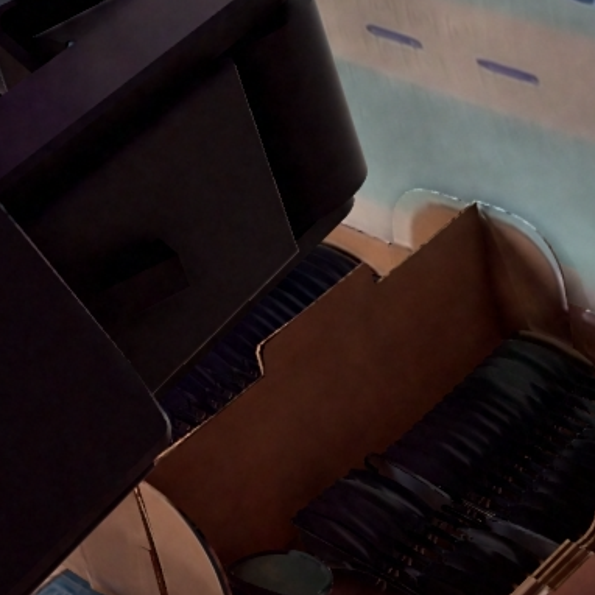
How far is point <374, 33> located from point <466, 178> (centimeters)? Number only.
9.4
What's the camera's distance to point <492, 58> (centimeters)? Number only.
88.2
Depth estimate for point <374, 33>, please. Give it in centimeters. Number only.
93.6
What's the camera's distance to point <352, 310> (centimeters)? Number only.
90.8
